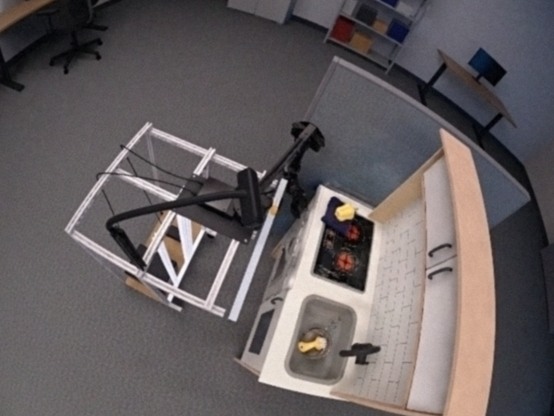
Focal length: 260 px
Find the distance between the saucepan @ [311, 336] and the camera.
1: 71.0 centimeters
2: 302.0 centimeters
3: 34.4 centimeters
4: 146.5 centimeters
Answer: 1: 71.0 centimeters
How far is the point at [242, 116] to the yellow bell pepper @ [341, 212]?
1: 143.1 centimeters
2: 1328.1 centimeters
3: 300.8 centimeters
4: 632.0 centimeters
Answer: 1: 143.1 centimeters
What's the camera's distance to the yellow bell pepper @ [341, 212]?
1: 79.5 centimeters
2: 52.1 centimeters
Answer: 1: 79.5 centimeters
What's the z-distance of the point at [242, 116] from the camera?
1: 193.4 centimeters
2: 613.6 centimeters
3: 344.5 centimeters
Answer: 1: 193.4 centimeters
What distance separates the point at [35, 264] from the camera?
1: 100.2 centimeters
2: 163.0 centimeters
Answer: 1: 100.2 centimeters
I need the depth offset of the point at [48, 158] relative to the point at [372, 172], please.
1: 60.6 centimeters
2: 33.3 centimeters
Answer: 2: 33.3 centimeters
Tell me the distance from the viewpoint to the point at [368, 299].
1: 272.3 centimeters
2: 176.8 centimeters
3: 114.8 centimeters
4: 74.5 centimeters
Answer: 4: 74.5 centimeters
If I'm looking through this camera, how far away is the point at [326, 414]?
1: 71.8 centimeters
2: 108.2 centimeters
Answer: 2: 108.2 centimeters
